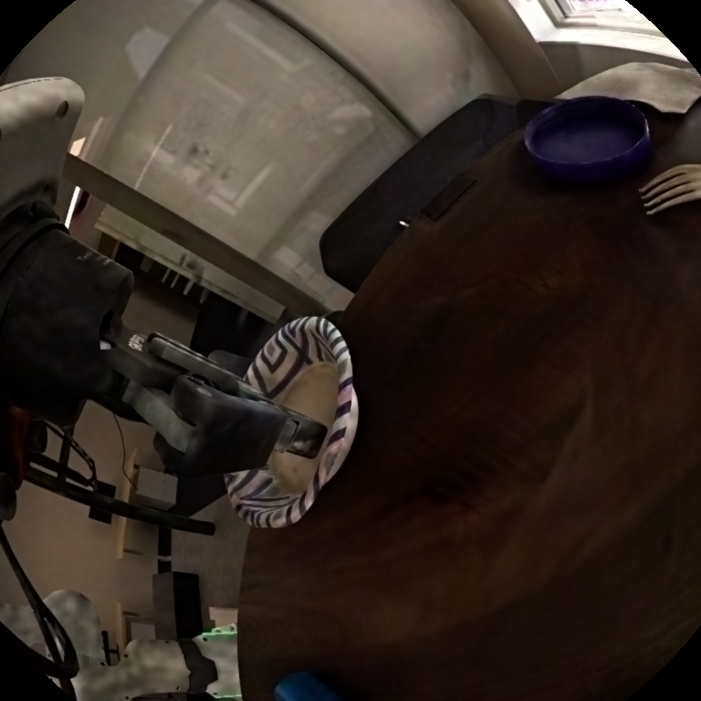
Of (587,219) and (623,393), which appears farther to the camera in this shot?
(587,219)

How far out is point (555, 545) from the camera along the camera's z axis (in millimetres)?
82

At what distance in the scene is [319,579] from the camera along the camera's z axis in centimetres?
15.2

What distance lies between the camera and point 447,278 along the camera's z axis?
184mm

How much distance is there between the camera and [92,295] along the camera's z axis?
0.256 ft

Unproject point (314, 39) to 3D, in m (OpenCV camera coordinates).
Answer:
(-0.138, -1.186, 0.735)

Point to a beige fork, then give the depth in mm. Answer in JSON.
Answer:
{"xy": [646, 197], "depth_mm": 93}

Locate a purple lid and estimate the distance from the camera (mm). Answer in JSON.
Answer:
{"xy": [565, 138], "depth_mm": 144}

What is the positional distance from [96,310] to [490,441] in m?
0.165

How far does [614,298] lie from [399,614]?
0.180 metres

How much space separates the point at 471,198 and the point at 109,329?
0.233 meters

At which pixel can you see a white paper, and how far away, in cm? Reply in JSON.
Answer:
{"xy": [580, 91], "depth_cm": 14.1}

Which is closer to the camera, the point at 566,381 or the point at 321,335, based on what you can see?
the point at 566,381

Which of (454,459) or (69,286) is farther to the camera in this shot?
(454,459)

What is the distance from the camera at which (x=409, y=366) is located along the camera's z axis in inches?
7.00

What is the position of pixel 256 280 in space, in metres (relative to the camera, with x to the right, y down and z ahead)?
(-0.494, -0.365, 1.526)

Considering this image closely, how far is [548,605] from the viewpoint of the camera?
7.1 cm

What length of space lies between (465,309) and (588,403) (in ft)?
0.283

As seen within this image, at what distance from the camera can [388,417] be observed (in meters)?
0.173

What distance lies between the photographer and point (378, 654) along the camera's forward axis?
0.334 feet
